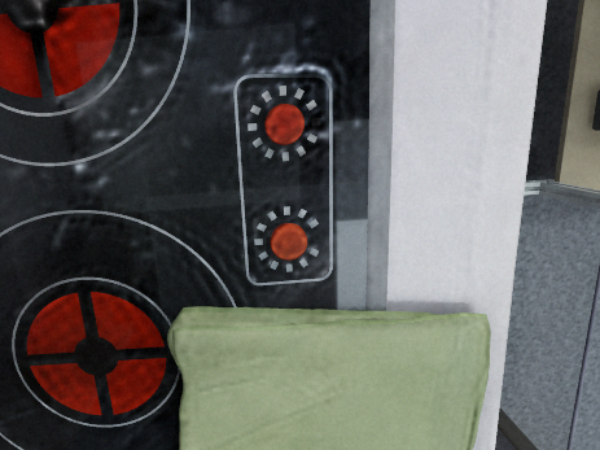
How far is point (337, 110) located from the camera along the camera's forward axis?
0.448 ft

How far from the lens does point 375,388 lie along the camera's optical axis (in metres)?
0.152

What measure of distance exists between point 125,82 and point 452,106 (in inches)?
3.96

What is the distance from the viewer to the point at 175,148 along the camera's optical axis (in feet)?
0.431

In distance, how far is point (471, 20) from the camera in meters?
0.141

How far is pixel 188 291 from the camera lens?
0.467 ft

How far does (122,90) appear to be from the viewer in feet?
0.411

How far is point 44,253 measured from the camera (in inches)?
5.19

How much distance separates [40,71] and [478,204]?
0.472 ft

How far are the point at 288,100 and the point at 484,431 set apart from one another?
5.72 inches

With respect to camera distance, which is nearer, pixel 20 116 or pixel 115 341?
pixel 20 116

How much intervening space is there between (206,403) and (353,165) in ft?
0.312

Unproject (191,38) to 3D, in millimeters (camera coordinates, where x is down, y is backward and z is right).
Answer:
(-54, -126, -34)

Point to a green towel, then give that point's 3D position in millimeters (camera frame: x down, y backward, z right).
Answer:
(390, 441), at (79, -158, 30)

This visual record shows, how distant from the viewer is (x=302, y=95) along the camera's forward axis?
5.28 inches

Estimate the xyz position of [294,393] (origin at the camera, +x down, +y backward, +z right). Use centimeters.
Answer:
(6.0, -14.9, -0.4)
